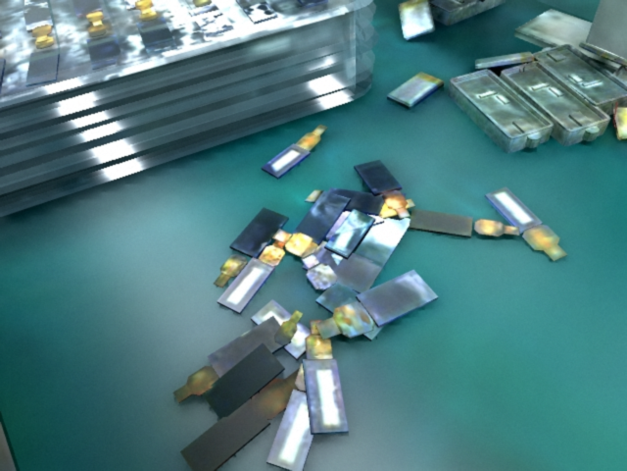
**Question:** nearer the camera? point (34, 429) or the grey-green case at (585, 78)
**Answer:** Point (34, 429)

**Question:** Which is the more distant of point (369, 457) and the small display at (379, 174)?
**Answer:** The small display at (379, 174)

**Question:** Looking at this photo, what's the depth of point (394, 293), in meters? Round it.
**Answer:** 0.20 m

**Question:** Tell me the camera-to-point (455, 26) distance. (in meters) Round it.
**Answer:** 0.34 m

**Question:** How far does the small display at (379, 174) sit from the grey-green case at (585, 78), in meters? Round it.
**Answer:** 0.14 m

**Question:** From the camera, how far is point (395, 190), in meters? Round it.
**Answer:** 0.23 m

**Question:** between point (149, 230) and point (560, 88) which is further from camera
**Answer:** Point (560, 88)

